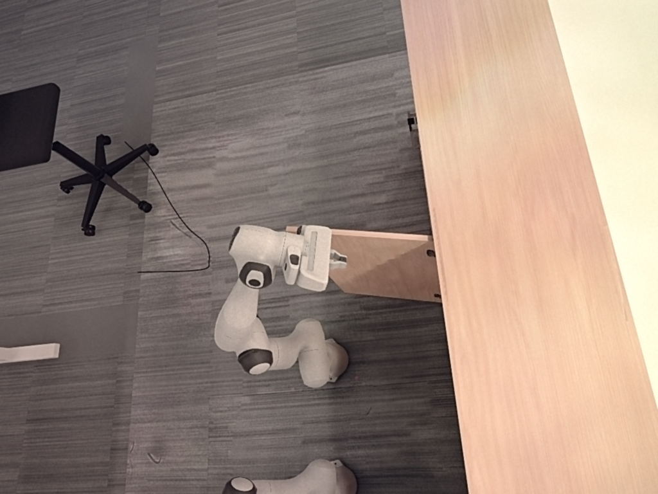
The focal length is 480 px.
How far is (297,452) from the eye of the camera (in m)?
2.036

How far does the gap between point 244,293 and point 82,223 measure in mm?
1637

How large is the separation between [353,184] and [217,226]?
2.422 feet

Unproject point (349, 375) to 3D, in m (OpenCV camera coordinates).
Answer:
(0.091, 0.561, 2.081)

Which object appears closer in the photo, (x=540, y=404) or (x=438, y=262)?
(x=540, y=404)

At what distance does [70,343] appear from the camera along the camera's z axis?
247.4 centimetres

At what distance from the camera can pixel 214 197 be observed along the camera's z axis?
8.319ft

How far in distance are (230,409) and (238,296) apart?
994 mm

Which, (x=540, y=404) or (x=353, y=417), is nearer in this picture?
(x=540, y=404)

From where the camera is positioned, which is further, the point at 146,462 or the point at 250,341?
the point at 146,462

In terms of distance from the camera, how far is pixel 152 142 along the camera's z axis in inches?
108.45

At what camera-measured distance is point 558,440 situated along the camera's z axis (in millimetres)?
1053

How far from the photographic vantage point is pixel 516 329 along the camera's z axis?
1.143 metres

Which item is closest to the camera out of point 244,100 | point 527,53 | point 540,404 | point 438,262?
point 540,404

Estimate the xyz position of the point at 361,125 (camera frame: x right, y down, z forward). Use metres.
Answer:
(0.167, -0.622, 2.453)

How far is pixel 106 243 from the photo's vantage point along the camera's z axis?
8.578ft

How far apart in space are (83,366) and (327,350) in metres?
1.355

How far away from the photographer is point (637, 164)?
1.328 metres

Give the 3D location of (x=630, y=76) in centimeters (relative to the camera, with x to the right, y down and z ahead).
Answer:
(88.8, -50.2, 141.0)

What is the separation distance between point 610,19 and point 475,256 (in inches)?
36.26

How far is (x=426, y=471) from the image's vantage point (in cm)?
189.4

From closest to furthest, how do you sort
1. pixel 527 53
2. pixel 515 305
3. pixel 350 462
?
pixel 515 305 < pixel 527 53 < pixel 350 462

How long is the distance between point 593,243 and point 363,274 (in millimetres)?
813
